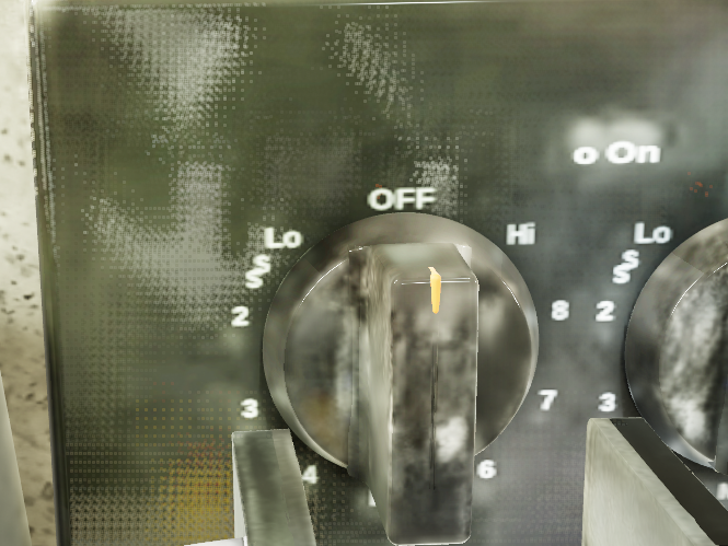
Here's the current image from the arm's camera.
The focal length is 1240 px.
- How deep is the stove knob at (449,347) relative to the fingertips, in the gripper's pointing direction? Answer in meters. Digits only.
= 0.041
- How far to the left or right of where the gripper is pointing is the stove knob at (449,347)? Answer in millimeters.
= right by 10
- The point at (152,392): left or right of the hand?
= left
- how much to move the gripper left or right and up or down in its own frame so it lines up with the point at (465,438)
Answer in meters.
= right by 0.014, then down by 0.010
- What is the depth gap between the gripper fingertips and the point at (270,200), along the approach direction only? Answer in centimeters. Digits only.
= 8.0
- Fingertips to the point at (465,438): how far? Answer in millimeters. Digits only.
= 44
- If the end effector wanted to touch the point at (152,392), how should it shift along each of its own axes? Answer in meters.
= left by 0.040, then down by 0.016, then forward by 0.080
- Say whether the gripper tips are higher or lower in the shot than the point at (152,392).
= Lower
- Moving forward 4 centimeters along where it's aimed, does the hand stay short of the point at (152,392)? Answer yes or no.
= Yes
